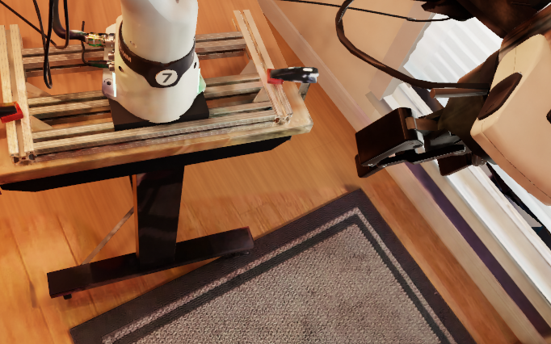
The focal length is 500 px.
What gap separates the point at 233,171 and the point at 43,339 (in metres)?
0.814

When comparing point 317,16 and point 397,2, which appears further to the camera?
point 317,16

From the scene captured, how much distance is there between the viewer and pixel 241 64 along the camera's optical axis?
1078mm

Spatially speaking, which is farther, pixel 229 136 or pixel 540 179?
pixel 229 136

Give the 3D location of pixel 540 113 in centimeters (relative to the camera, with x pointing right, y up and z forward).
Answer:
(14.1, 3.1, 26.6)

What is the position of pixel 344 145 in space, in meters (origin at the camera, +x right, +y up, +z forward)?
(0.281, 0.107, 2.037)

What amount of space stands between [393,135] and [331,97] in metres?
1.813

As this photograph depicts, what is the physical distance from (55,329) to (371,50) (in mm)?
1396

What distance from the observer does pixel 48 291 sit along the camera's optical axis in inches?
59.34

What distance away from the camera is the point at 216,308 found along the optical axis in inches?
62.24

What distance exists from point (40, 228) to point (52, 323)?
30.9 centimetres

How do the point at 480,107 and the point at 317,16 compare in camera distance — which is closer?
the point at 480,107

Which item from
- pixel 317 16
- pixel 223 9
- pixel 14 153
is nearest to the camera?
pixel 14 153

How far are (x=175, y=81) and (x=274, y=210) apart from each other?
1.037 meters

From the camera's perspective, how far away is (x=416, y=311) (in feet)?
5.631

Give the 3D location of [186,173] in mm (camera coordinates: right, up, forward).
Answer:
(-323, -4, 1817)

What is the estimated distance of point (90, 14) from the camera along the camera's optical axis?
106.2cm

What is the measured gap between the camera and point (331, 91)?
6.982ft

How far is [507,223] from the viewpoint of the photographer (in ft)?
5.474

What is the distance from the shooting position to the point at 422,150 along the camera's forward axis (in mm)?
1817

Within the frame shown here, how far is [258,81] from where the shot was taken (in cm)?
101.1

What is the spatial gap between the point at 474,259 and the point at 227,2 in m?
1.250

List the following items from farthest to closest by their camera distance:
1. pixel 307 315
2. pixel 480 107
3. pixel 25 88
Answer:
pixel 307 315 → pixel 25 88 → pixel 480 107
